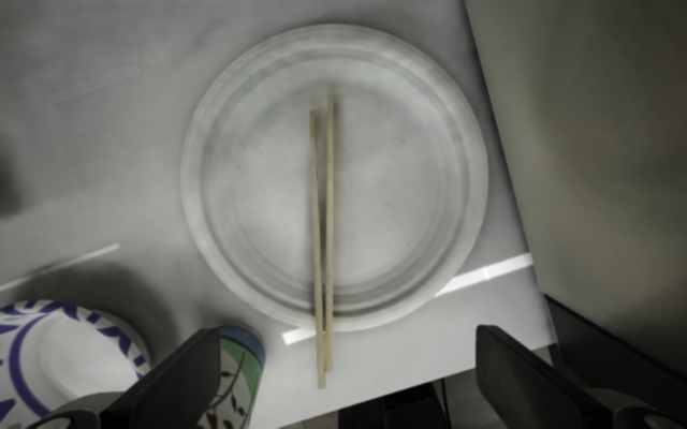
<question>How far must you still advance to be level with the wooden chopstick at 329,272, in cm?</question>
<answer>10.0 centimeters.</answer>
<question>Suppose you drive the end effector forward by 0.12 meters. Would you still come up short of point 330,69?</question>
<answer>no</answer>
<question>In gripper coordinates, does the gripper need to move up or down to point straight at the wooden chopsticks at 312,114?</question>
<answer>You'd move up.</answer>
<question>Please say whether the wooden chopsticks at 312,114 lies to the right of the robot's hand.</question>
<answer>no</answer>
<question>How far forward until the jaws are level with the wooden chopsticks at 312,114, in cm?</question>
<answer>I'd say 10.1 centimeters.</answer>
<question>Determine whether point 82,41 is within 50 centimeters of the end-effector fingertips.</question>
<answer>yes</answer>
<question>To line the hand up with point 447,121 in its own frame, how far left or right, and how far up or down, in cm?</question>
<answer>You'd move 7.2 centimeters right and 11.1 centimeters up.</answer>
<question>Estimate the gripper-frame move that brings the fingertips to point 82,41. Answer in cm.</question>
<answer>It's 20.0 centimeters left, 17.5 centimeters up and 10.1 centimeters forward in the gripper's frame.</answer>
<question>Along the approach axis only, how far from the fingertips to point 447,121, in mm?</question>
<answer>About 90 millimeters.</answer>
